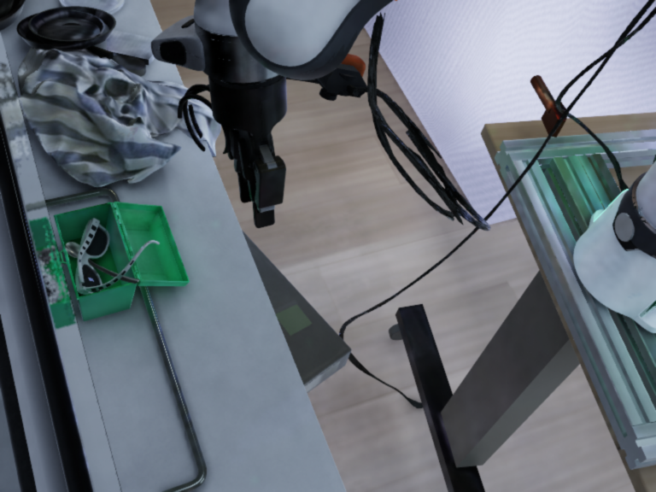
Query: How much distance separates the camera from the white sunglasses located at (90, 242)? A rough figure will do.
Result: 1.02 meters
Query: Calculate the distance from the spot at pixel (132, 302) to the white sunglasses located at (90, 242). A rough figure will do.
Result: 0.10 meters
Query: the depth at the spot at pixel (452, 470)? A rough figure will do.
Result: 1.47 meters
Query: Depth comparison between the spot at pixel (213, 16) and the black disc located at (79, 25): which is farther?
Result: the black disc located at (79, 25)
